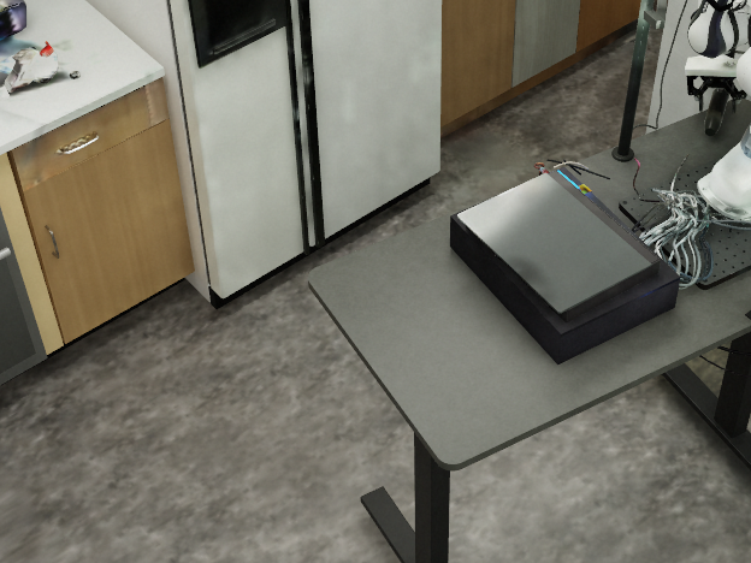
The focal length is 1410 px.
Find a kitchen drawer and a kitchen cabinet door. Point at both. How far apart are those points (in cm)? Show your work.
Kitchen drawer: at (57, 156), depth ≈ 363.1 cm
Kitchen cabinet door: at (117, 203), depth ≈ 387.0 cm
Gap in the image plane ≈ 15.6 cm
Depth gap = 387.0 - 363.1 = 23.9 cm
Total distance = sqrt(gap in the image plane^2 + depth gap^2) = sqrt(15.6^2 + 23.9^2) = 28.5 cm
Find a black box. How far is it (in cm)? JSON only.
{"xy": [644, 308], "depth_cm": 286.9}
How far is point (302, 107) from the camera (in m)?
3.929
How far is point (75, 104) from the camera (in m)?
3.581
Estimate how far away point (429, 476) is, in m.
3.146
